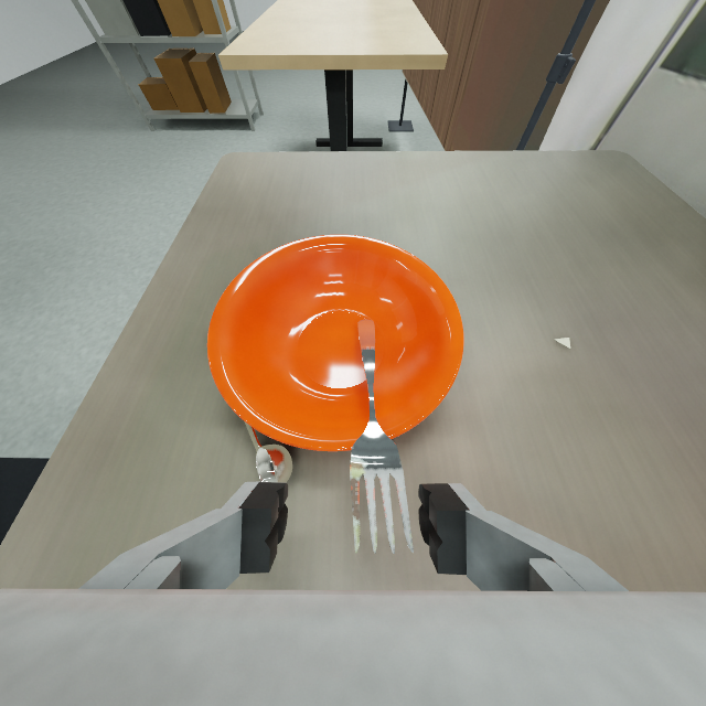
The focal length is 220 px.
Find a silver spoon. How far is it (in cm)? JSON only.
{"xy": [279, 461], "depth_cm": 13.9}
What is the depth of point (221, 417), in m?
0.177
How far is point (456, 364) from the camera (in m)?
0.135
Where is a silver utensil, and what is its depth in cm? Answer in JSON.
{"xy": [374, 461], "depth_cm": 10.5}
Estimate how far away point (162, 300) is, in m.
0.232
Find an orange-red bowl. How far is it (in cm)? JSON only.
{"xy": [310, 316], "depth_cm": 20.5}
